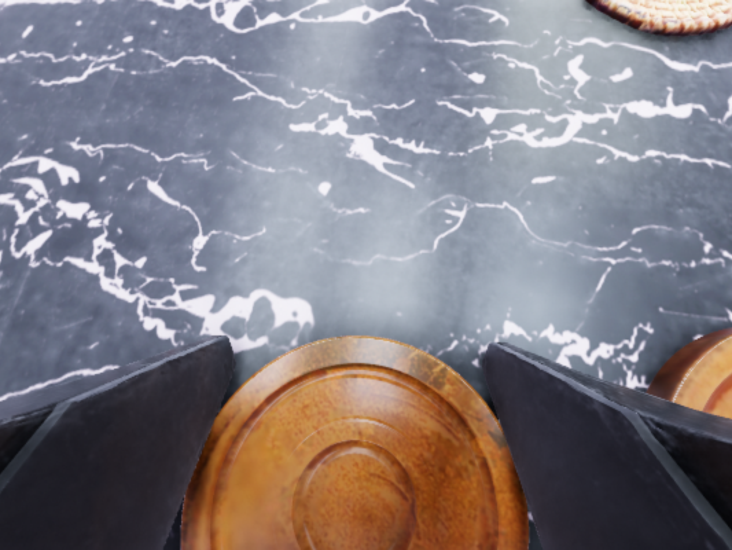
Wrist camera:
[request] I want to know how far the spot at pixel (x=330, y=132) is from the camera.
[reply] 15.3 centimeters or so.
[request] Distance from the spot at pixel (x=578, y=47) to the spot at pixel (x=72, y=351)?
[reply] The distance is about 26.3 centimeters.
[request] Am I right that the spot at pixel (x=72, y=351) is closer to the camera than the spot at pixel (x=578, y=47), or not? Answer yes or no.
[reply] Yes
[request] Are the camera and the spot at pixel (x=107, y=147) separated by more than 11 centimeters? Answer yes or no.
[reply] Yes
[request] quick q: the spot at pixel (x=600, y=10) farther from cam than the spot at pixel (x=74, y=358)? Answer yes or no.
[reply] Yes
